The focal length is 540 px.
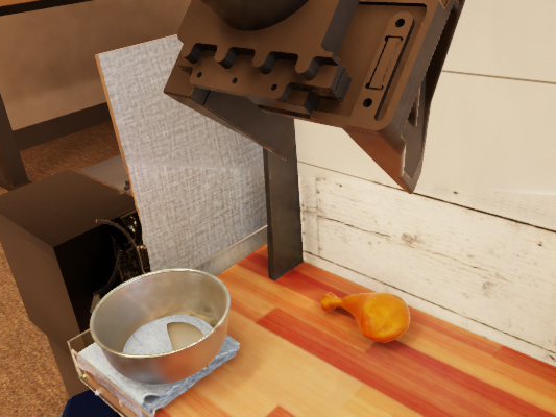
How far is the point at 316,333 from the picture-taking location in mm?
488

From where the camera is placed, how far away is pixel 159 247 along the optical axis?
558 mm

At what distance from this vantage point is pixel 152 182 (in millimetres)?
536

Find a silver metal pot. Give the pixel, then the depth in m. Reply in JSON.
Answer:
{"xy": [154, 293], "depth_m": 0.505}

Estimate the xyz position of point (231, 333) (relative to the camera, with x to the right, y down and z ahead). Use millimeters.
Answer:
(-43, 115, 497)

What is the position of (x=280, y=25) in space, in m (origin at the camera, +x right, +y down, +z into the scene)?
(0.001, -0.065, 0.191)

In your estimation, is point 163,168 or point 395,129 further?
point 163,168

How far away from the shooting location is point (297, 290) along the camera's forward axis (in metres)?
0.547

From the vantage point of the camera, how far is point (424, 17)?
182 mm

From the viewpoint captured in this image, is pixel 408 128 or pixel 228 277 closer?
pixel 408 128

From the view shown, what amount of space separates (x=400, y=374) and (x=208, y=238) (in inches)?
10.52

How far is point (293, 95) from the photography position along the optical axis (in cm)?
19.3

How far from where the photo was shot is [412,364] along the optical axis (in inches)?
17.54

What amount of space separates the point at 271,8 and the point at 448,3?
2.37 inches

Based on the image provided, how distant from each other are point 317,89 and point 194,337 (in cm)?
34.6

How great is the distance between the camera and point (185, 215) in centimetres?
57.6

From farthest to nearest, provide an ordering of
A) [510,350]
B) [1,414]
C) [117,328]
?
1. [1,414]
2. [117,328]
3. [510,350]

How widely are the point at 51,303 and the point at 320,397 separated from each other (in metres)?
0.476
